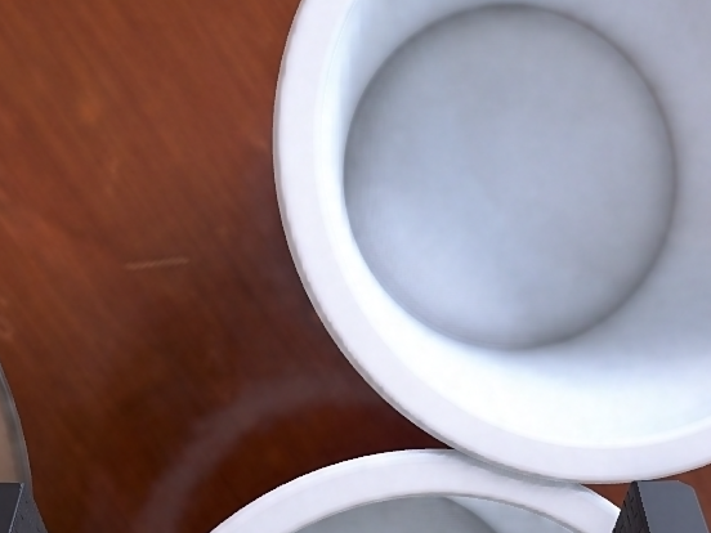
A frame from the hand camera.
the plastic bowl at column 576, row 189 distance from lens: 21 centimetres
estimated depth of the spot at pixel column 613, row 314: 21 centimetres
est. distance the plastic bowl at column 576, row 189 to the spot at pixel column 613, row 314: 3 centimetres
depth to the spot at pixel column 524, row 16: 21 centimetres
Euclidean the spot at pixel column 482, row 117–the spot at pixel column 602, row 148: 3 centimetres
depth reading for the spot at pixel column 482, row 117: 21 centimetres
